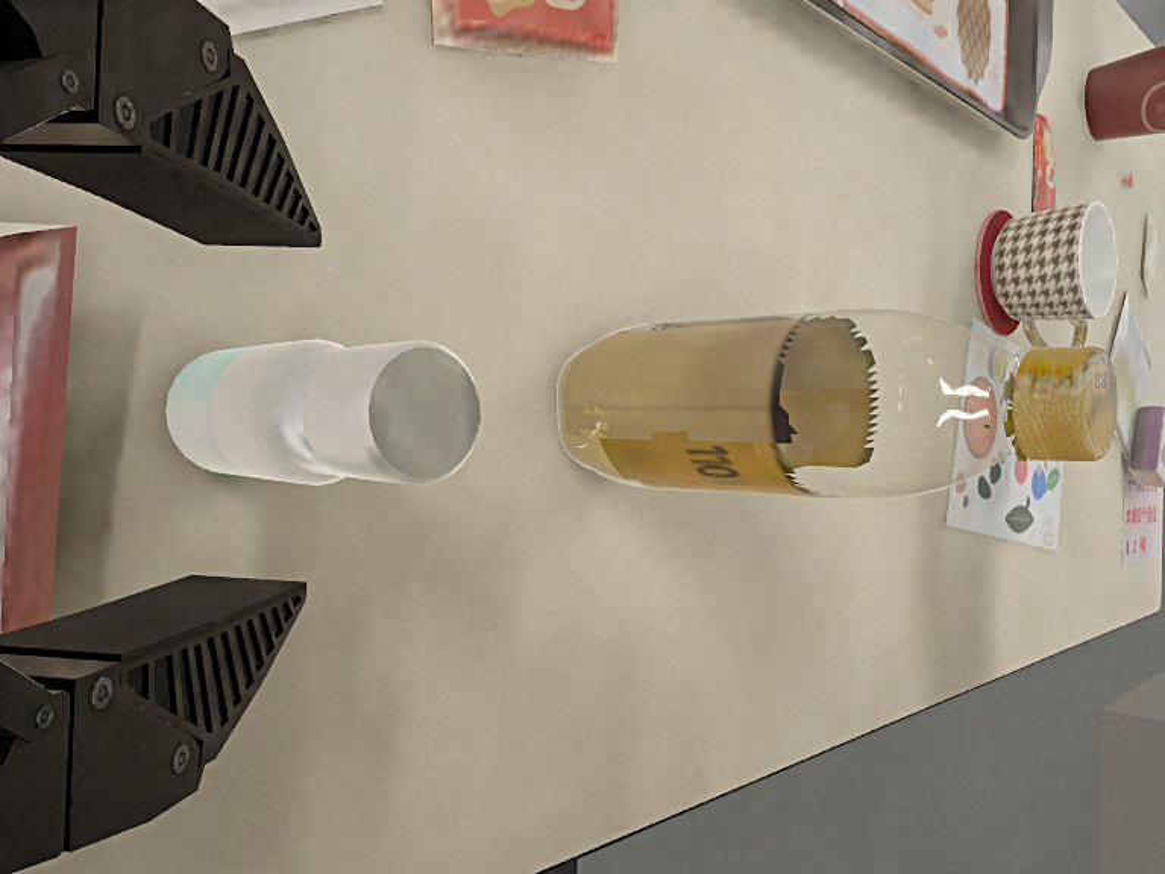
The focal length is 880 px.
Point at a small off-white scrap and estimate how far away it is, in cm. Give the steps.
Location: (1155, 242)
Edges: (1146, 298), (1152, 223)
Size in pixels = √((1152 - 1146)² + (298 - 223)²) = 75 px
Physical size ≈ 7.6 cm
Distance = focal length · physical size / size in pixels = 880 · 7.6 / 75 = 89.2 cm
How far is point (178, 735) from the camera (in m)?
0.15
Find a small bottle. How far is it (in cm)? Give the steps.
Location: (240, 396)
Edges: (255, 477), (256, 346)
Size in pixels = √((256 - 255)² + (477 - 346)²) = 131 px
Physical size ≈ 3.4 cm
Distance = focal length · physical size / size in pixels = 880 · 3.4 / 131 = 22.8 cm
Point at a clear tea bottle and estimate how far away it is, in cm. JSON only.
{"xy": [866, 434], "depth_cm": 24.8}
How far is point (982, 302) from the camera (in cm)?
61.7
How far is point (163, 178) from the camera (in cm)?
14.4
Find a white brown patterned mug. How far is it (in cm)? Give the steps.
Location: (1029, 275)
Edges: (993, 289), (1116, 269)
Size in pixels = √((1116 - 993)² + (289 - 269)²) = 125 px
Physical size ≈ 9.2 cm
Distance = focal length · physical size / size in pixels = 880 · 9.2 / 125 = 64.8 cm
